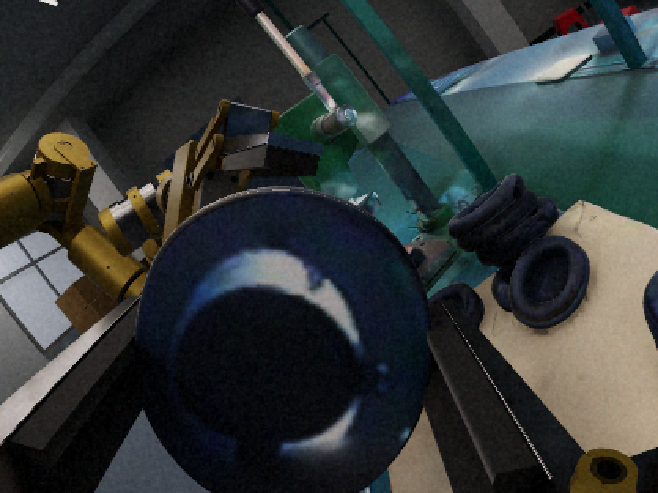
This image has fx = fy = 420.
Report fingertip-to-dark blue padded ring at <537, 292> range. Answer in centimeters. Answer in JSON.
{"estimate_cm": 32.6}
